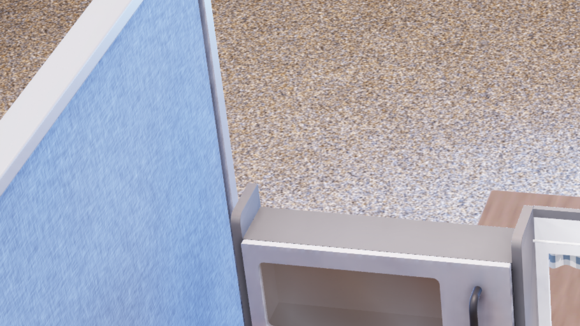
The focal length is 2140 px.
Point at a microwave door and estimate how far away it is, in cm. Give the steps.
Pixel: (280, 284)
Opposite edges: (247, 293), (513, 317)
Span in pixels = sqrt((513 - 247)^2 + (317 - 293)^2) = 267 px
Real span: about 32.1 cm
Depth = focal length * real span / span in pixels = 2140 * 32.1 / 267 = 257.3 cm
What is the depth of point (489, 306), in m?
2.453
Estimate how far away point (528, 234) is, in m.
2.440
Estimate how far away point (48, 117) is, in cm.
216.3
